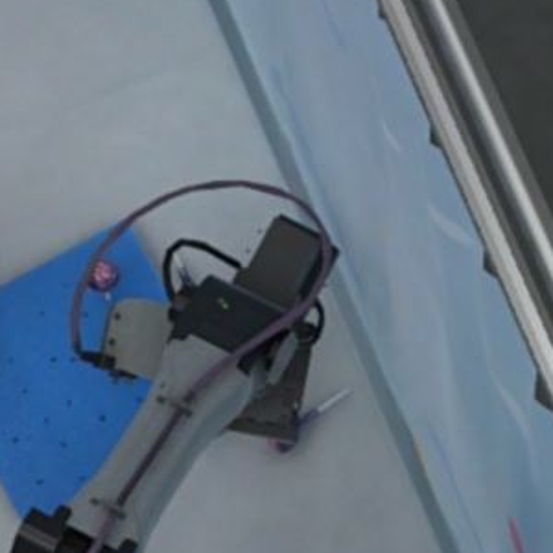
Question: What's nearer the camera in this picture, point <284, 509> or point <539, 11>? Reply in plain English.
Answer: The nearer one is point <284, 509>.

Question: How far away from the viewer does point <161, 375> sit? Reply in plain English.
Answer: The camera is 2.76 m from point <161, 375>.

Question: depth of point <190, 518>
Reply in plain English.
Answer: It's roughly 3.11 m from the lens.

Question: distance camera point <113, 282>
Reply in plain English.
Answer: 3.10 m.

Question: Is distance camera to point <329, 397> smaller than 7 m?
Answer: Yes.

Question: I need to know if point <98, 87> is closer than 1.9 m to the camera.
Answer: No.

